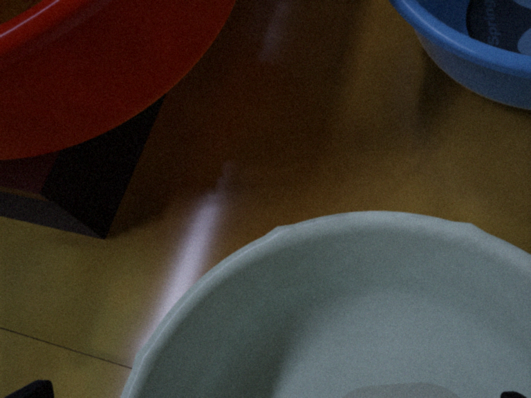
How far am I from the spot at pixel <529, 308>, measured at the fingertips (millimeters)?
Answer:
approximately 322 mm
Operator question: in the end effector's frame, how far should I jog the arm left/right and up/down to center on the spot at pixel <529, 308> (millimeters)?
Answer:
right 170 mm / down 126 mm
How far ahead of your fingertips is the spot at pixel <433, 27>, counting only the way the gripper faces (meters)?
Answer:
approximately 0.379 m
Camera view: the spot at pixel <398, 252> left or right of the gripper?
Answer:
right
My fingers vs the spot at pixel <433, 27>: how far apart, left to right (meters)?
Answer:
right 0.121 m
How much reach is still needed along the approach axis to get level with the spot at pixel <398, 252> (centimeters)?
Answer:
approximately 28.5 cm
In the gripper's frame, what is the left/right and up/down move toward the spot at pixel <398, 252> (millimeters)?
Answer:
right 88 mm / down 107 mm
